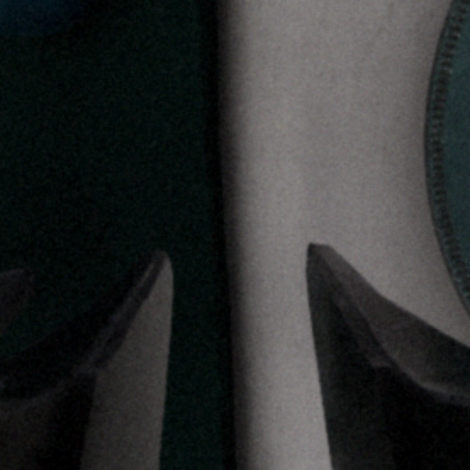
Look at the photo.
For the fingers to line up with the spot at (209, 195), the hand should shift 1.1 centimetres left.
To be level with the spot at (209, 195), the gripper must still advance 7.4 centimetres.
